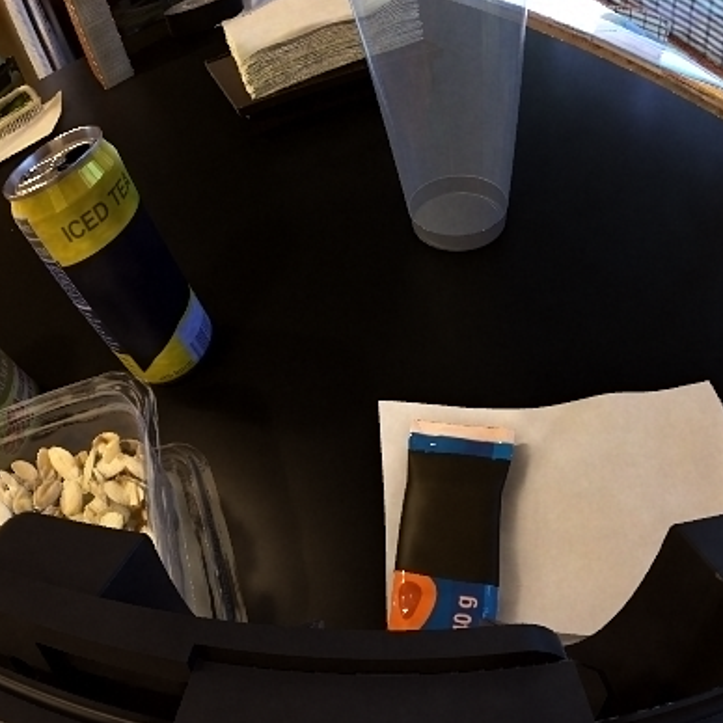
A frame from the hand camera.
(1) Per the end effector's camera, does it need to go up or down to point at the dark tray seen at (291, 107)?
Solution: up
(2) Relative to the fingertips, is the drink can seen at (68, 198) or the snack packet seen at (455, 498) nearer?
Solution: snack packet
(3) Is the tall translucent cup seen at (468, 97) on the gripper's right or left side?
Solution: right
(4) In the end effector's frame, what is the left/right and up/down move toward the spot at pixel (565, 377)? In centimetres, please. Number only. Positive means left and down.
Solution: -8.4, -3.8
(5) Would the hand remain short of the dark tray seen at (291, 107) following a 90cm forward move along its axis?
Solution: no
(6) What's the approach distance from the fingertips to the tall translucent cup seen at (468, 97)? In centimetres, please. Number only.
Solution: 13.1
